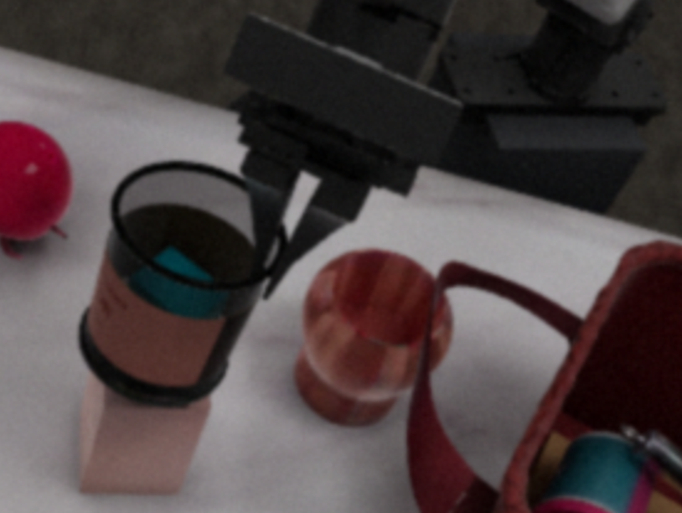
- the reddish-brown rounded vessel @ 383,328 camera depth: 88.7 centimeters
- distance from camera to pixel 561,239: 105.3 centimeters
- distance between pixel 393,392 and the reddish-brown rounded vessel @ 383,328: 6.5 centimeters
